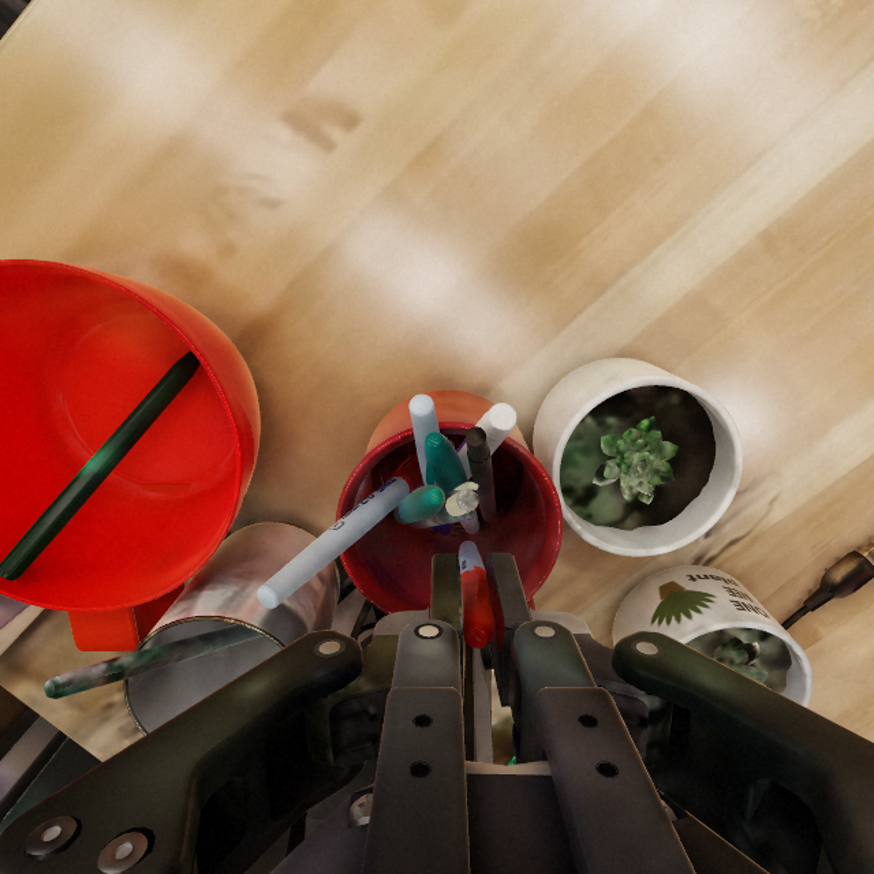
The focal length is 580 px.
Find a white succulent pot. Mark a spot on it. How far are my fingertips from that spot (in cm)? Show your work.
Where the fingertips would meet: at (473, 587), depth ≈ 16.1 cm
White succulent pot: at (622, 429), depth ≈ 26.1 cm
Forward = object depth − fingertip depth = 26.1 − 16.1 = 10.0 cm
Right of the fingertips ≈ 7.3 cm
Down from the fingertips ≈ -4.5 cm
Total distance = √(forward² + right² + down²) = √(10.0² + 7.3² + (-4.5)²) = 13.2 cm
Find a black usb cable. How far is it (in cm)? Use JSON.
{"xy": [858, 564], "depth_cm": 30.9}
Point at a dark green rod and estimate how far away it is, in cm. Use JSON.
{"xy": [53, 523], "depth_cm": 23.9}
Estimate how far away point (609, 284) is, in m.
0.277
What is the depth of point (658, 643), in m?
0.111
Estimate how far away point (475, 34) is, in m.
0.248
